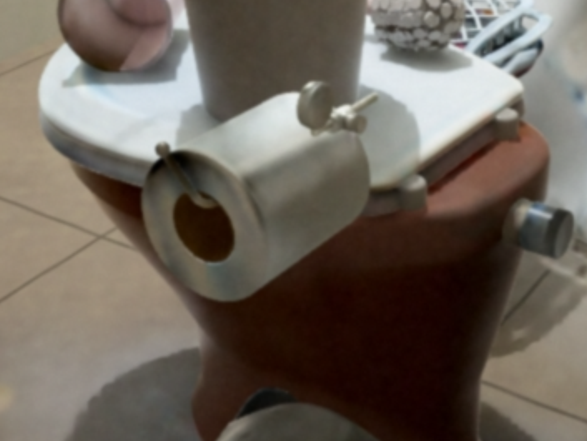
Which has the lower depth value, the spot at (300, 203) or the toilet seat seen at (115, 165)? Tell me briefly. It's the spot at (300, 203).
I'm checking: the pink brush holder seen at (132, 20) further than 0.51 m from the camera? yes
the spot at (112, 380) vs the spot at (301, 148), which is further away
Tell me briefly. The spot at (112, 380), I'd say.
